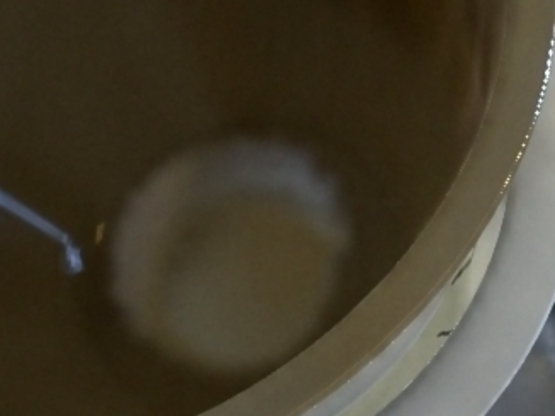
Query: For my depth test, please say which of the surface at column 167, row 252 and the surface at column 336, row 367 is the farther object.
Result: The surface at column 167, row 252.
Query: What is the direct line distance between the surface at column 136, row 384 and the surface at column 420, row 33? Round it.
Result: 18 centimetres.
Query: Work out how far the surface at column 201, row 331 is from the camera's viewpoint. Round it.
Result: 35 centimetres.
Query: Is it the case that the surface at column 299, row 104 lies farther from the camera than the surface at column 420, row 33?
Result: Yep.
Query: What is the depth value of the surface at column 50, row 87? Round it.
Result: 34 centimetres.
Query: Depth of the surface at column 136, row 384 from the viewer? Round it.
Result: 33 centimetres.
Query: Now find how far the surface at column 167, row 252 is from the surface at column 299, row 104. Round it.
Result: 9 centimetres.
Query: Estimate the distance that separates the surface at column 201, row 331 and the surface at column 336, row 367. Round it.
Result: 21 centimetres.
